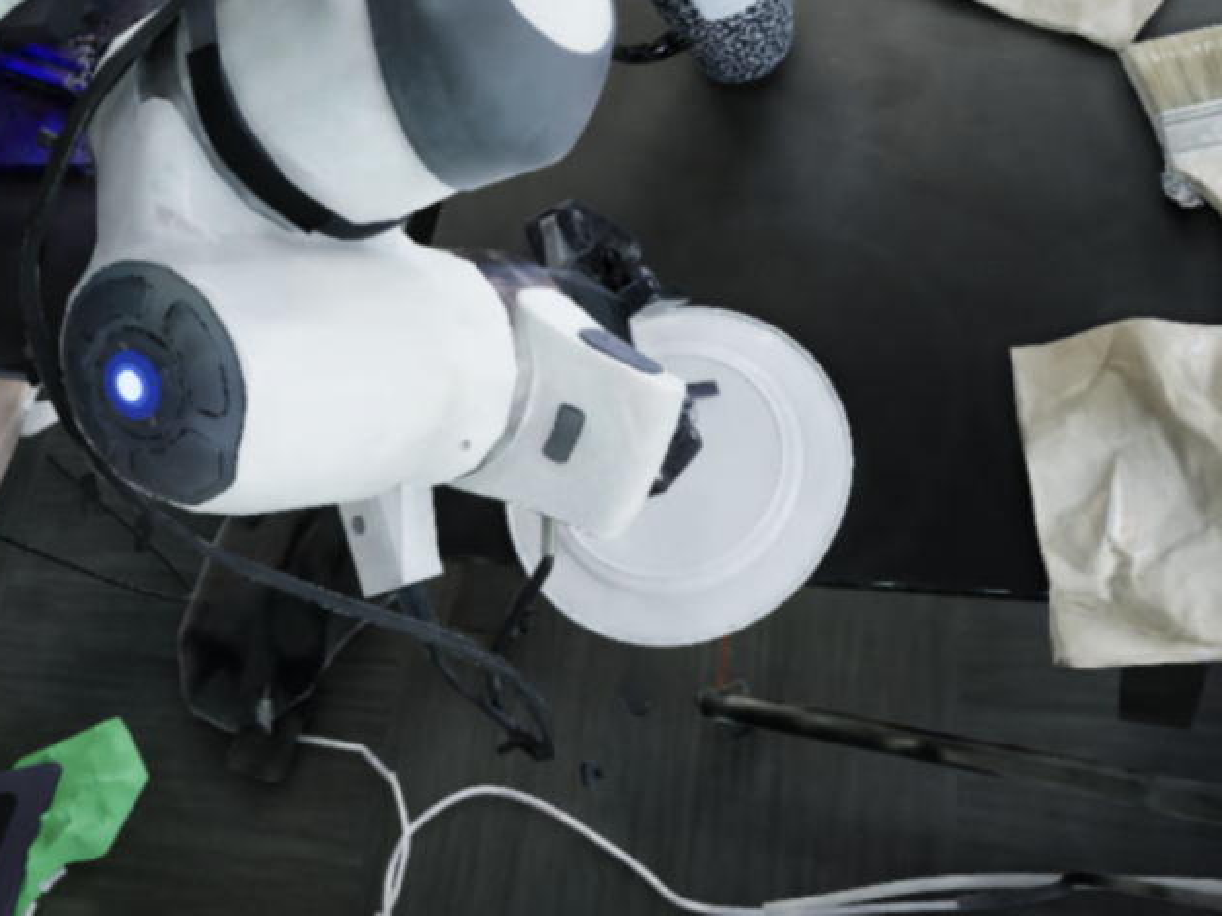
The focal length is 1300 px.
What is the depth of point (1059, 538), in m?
0.608
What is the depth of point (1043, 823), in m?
1.187
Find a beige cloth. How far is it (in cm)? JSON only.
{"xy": [1135, 548], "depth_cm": 59.2}
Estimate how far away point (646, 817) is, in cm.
131.7
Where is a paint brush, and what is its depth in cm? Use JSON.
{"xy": [1193, 78], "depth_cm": 67.1}
